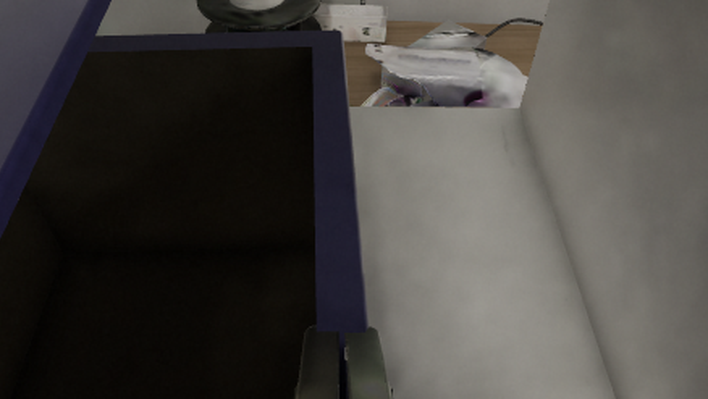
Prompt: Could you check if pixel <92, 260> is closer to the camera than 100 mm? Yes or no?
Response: no

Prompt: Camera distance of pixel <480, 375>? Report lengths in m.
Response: I'd estimate 0.224 m.

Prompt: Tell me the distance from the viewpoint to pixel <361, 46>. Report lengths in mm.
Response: Roughly 1133 mm from the viewpoint.

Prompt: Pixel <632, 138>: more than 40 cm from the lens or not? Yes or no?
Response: no

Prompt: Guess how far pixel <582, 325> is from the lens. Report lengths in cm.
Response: Close to 24.1 cm.

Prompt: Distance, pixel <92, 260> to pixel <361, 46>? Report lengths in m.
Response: Close to 0.948 m.

